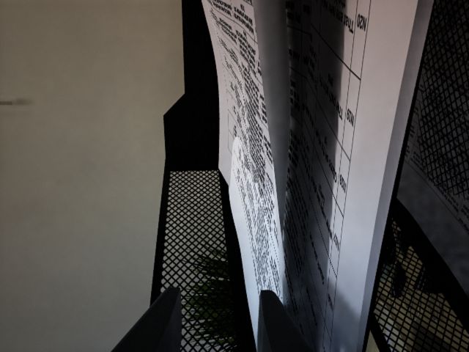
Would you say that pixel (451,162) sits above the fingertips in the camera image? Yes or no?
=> yes
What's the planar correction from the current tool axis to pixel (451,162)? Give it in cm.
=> right 13.5 / down 5.9
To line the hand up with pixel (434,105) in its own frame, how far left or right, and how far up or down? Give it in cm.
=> right 13.2 / down 3.6
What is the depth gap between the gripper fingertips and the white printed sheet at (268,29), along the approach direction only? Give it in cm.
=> 2.7
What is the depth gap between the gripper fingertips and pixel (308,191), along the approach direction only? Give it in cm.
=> 3.0
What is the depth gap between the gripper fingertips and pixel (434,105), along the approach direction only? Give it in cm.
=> 22.8
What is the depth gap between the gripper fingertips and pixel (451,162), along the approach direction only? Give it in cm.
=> 19.2
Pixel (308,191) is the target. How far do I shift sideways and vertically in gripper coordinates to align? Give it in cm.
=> right 2.3 / up 1.4
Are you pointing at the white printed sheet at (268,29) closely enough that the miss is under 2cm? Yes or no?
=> no
